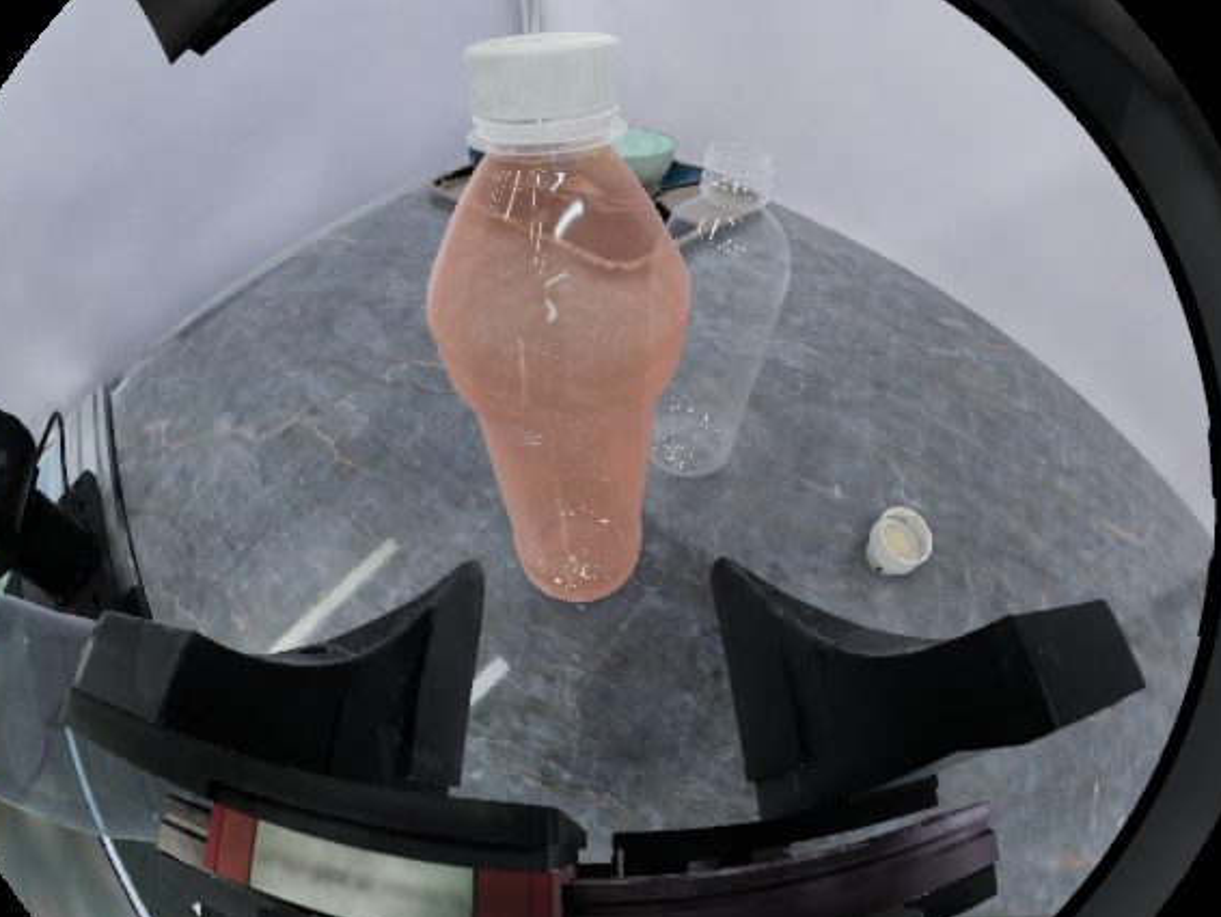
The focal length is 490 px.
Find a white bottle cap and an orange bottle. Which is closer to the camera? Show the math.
White bottle cap: at (592, 65), depth ≈ 6.3 cm
Orange bottle: at (570, 367), depth ≈ 9.7 cm
Comparison: 6.3 < 9.7
Closer to the camera: white bottle cap
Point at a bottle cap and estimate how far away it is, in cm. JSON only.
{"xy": [898, 534], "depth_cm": 23.7}
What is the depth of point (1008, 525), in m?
0.252
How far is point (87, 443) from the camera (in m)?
0.310
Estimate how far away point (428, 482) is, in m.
0.277
